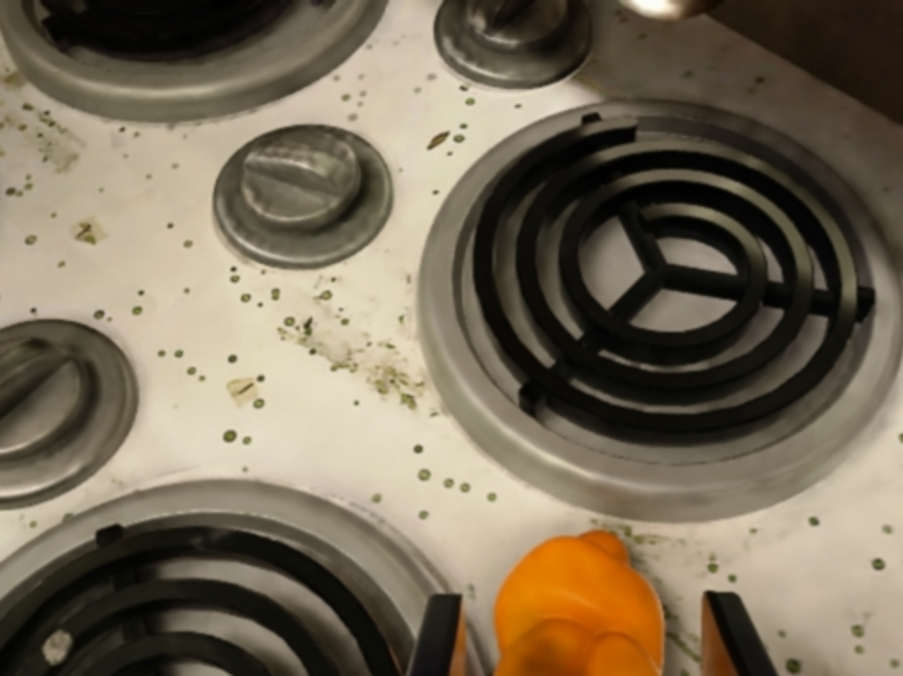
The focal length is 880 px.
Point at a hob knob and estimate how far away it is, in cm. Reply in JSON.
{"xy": [34, 382], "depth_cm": 22.2}
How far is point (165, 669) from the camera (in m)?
0.195
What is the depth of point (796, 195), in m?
0.245
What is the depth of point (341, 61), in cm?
29.3
